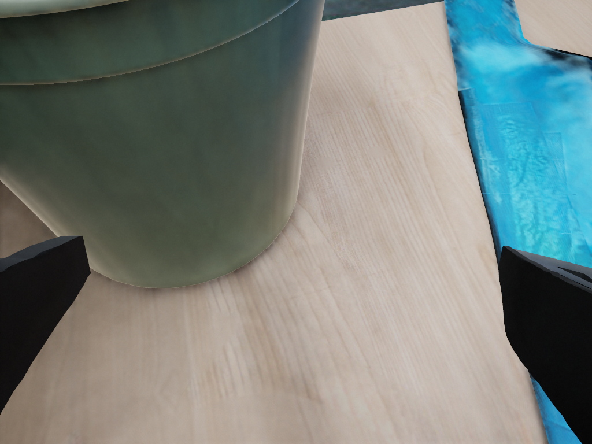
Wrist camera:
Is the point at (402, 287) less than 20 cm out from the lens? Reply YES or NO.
NO
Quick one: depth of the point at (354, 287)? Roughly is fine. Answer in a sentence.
The point at (354, 287) lies at roughly 28 cm from the camera.
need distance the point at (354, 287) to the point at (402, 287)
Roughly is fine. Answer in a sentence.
The point at (354, 287) and the point at (402, 287) are 3 cm apart.
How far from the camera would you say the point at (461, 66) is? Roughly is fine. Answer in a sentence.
The estimated depth of the point at (461, 66) from the camera is 40 cm.
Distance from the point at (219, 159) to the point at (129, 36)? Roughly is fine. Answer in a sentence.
Measured in 3D, the distance from the point at (129, 36) to the point at (219, 159) is 7 cm.
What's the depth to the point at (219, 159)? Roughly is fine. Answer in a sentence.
The estimated depth of the point at (219, 159) from the camera is 19 cm.
